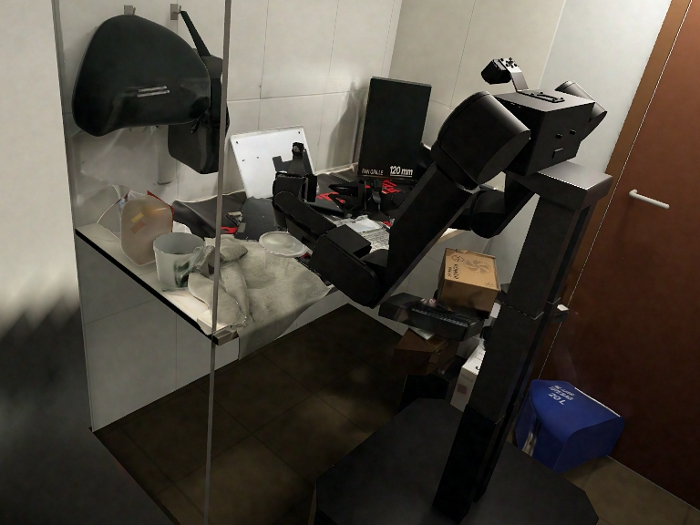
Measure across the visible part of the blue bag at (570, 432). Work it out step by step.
Actual span ≈ 37.5 cm
Edge pixels: (523, 402), (606, 455)
Span in the image = √((606 - 523)² + (455 - 402)²) = 98 px
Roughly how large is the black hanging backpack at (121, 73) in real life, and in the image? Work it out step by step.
Actual span ≈ 29.3 cm
Edge pixels: (75, 79), (204, 64)
Span in the image = √((204 - 75)² + (79 - 64)²) = 130 px
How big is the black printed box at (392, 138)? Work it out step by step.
Actual span ≈ 36.3 cm
Edge pixels: (386, 179), (401, 80)
Span in the image = √((401 - 386)² + (179 - 80)²) = 100 px
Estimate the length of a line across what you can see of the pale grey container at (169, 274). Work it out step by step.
Actual span ≈ 9.2 cm
Edge pixels: (156, 260), (197, 260)
Span in the image = 197 - 156 = 41 px
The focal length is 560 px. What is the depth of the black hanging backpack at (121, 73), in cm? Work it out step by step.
Distance from the camera = focal length × actual span / span in the image = 560 × 29.3 / 130 = 126.2 cm
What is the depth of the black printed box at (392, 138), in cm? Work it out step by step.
Distance from the camera = focal length × actual span / span in the image = 560 × 36.3 / 100 = 203.3 cm
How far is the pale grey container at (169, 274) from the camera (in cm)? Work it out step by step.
Distance from the camera = focal length × actual span / span in the image = 560 × 9.2 / 41 = 125.7 cm
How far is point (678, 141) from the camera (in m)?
1.626
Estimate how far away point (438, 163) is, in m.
0.963
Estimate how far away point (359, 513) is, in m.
1.400
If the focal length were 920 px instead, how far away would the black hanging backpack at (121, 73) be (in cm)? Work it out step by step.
Distance from the camera = focal length × actual span / span in the image = 920 × 29.3 / 130 = 207.4 cm
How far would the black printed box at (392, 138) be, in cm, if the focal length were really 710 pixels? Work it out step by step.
Distance from the camera = focal length × actual span / span in the image = 710 × 36.3 / 100 = 257.7 cm
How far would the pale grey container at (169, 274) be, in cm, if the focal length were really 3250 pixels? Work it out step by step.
Distance from the camera = focal length × actual span / span in the image = 3250 × 9.2 / 41 = 729.3 cm
